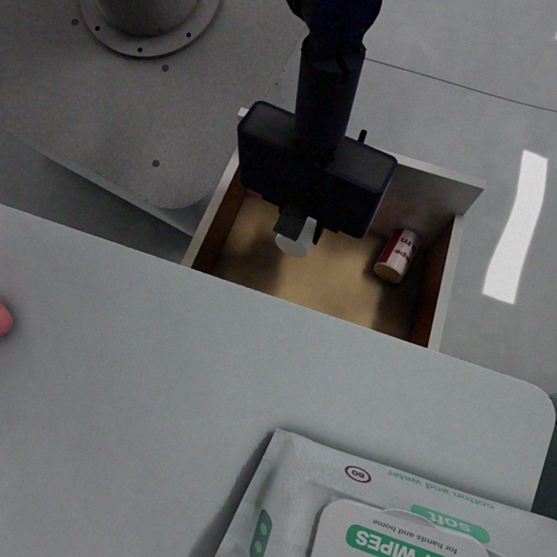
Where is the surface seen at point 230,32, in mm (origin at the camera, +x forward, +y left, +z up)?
(789, 81, 422)

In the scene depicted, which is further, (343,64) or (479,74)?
(479,74)

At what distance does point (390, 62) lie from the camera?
1.095 m

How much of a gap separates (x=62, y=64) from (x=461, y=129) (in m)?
0.844

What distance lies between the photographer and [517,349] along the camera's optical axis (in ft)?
3.305

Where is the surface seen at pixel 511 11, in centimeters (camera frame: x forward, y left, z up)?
(109.2, -55.3, 63.4)

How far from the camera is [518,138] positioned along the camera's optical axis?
3.468 feet

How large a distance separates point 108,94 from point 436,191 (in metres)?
0.579

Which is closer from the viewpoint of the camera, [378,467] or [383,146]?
[378,467]

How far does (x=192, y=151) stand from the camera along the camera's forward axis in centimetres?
77.0

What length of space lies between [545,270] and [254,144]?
2.817ft

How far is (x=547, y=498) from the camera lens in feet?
2.941

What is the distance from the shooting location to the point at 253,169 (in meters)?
0.466

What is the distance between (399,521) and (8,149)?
122.0 centimetres

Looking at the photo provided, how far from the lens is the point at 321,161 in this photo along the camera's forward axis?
16.49 inches

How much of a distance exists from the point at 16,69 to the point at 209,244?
54.8cm

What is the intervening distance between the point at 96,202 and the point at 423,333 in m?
0.864

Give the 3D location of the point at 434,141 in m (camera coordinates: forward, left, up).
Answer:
(1.068, -0.361, 0.319)

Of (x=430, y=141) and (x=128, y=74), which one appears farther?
(x=430, y=141)

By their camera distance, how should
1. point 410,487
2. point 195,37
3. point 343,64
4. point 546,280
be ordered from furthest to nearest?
point 546,280
point 195,37
point 343,64
point 410,487

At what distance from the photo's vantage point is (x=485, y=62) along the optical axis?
42.58 inches

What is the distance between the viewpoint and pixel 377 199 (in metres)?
0.418

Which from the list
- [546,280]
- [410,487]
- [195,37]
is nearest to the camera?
[410,487]
